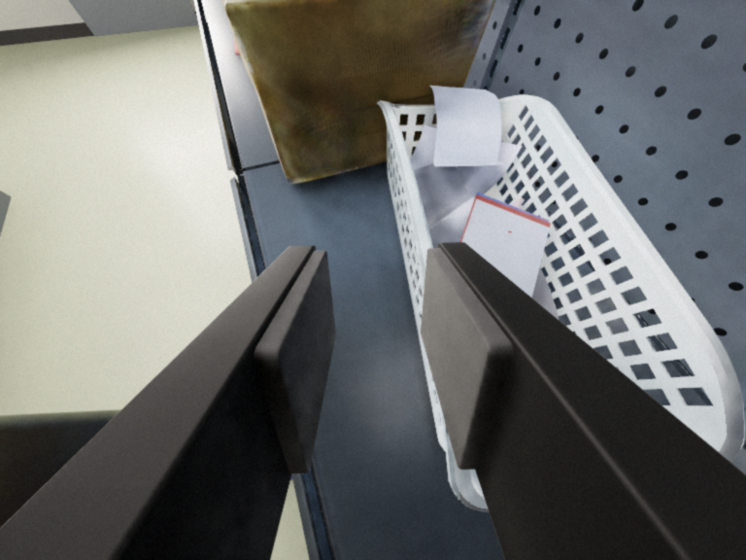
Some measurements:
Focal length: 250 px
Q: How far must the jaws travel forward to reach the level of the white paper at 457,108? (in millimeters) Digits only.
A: 185
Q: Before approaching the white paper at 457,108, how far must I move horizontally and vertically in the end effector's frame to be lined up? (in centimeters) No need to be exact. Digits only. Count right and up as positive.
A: (7, 7)
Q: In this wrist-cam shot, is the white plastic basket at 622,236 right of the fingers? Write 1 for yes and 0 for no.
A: 1
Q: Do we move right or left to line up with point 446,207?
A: right
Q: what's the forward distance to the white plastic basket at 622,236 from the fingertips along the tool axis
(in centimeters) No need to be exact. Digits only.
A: 7
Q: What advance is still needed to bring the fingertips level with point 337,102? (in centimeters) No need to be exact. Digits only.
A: 18
